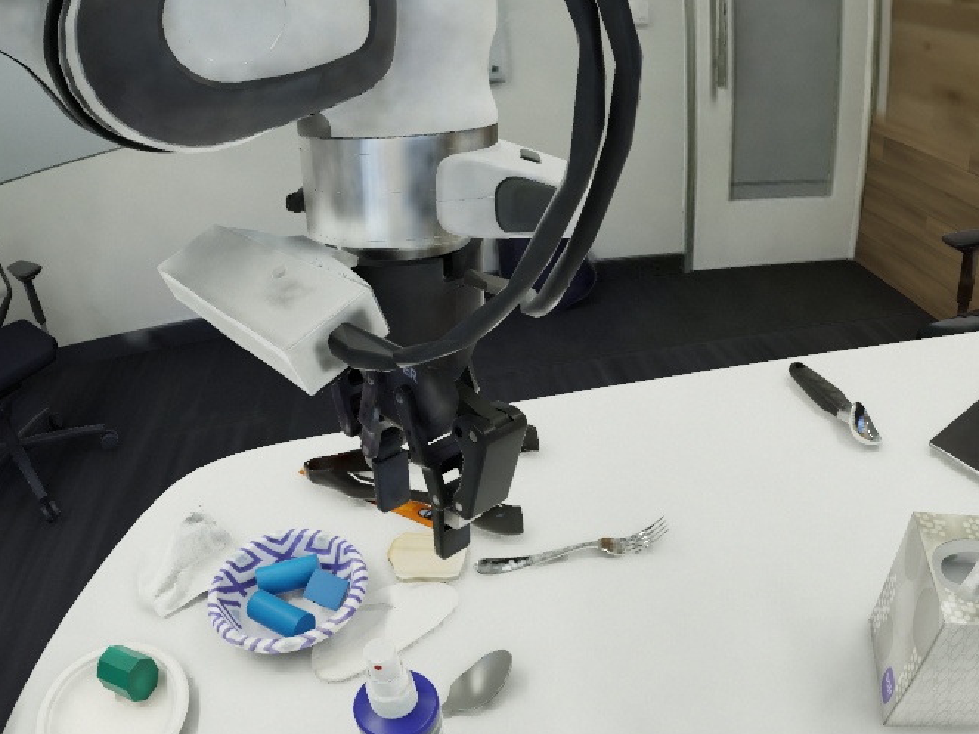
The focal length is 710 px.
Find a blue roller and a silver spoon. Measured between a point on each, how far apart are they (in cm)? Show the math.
Blue roller: pixel (287, 621), depth ~ 58.7 cm
Silver spoon: pixel (493, 671), depth ~ 55.0 cm
Gap across the image ~ 17.9 cm
Depth gap = 58.7 - 55.0 = 3.7 cm
Straight-line distance = sqrt(gap across the image**2 + depth gap**2) = sqrt(17.9**2 + 3.7**2) = 18.3 cm
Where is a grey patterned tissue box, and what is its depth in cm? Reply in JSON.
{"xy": [976, 600], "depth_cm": 39.7}
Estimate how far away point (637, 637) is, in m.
0.58
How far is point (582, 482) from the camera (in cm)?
75.1
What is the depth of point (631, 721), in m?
0.51
